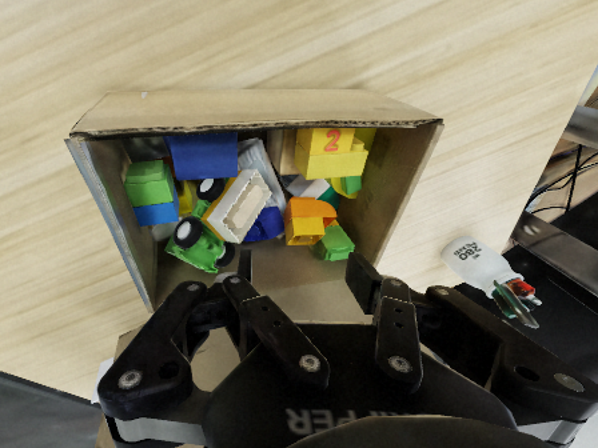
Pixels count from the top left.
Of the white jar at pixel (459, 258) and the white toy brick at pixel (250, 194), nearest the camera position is the white toy brick.
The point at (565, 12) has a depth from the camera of 313 mm.
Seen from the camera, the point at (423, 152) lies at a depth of 210 mm.
